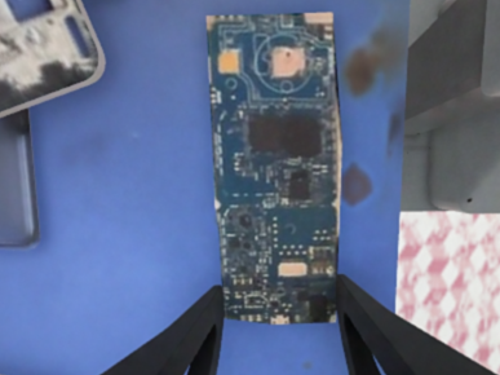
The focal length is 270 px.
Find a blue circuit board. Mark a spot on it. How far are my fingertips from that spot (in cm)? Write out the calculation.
Where the fingertips would meet: pixel (279, 292), depth: about 11.1 cm
Blue circuit board: pixel (275, 247), depth: about 10.8 cm
Forward = object depth - fingertip depth = 10.8 - 11.1 = -0.3 cm
Right of the fingertips: about -0.1 cm
Down from the fingertips: about -1.9 cm
Total distance = sqrt(forward^2 + right^2 + down^2) = sqrt((-0.3)^2 + (-0.1)^2 + (-1.9)^2) = 1.9 cm
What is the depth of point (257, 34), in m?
0.098
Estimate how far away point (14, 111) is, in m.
0.098
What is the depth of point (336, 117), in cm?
10.2
